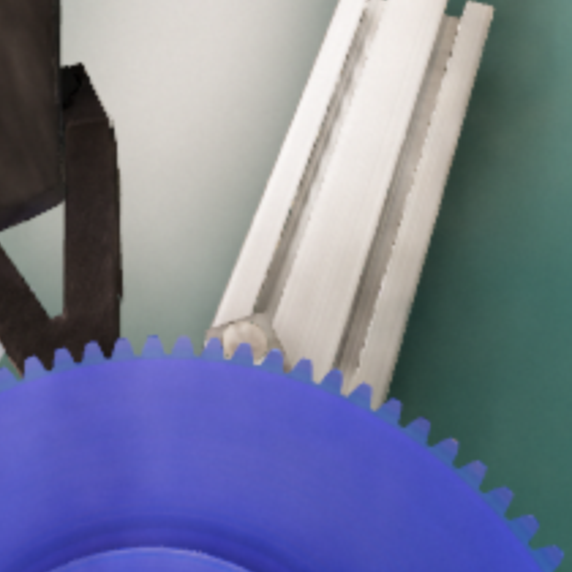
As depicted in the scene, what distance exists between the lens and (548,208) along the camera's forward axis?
0.329 m

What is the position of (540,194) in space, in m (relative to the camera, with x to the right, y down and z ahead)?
(0.100, -0.036, 0.331)

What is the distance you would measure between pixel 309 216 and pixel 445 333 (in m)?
0.066

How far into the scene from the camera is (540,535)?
0.270m

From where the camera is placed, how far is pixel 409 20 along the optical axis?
0.326 meters

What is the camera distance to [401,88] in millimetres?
310

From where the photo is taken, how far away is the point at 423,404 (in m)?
0.286

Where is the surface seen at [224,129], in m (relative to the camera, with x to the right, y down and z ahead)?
(-0.027, -0.066, 0.332)

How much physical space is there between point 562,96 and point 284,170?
0.459ft

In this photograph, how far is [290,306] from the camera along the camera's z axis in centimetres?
26.5

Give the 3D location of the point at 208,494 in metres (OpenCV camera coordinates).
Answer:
(-0.011, 0.029, 0.110)

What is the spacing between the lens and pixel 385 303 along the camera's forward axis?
0.269 metres

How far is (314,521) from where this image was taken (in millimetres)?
109

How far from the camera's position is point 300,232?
0.289 m

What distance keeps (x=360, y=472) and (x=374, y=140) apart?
0.666 feet
